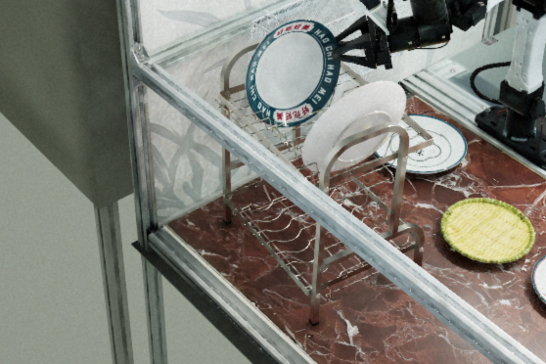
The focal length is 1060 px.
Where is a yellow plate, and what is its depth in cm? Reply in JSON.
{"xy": [477, 241], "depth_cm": 205.1}
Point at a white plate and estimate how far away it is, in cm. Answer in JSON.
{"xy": [284, 62], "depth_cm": 187.4}
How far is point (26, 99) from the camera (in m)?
2.315
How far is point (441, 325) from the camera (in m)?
1.890
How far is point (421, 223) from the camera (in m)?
2.099
